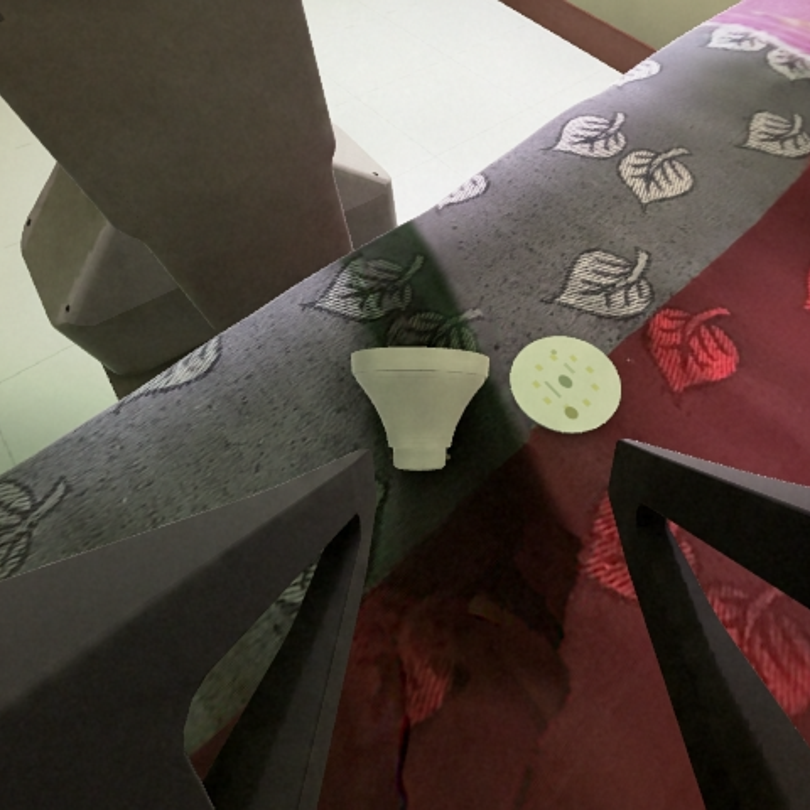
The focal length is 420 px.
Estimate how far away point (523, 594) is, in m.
0.171
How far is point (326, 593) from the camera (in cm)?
7.4
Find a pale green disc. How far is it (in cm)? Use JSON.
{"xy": [559, 402], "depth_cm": 20.8}
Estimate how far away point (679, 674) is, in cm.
6.6
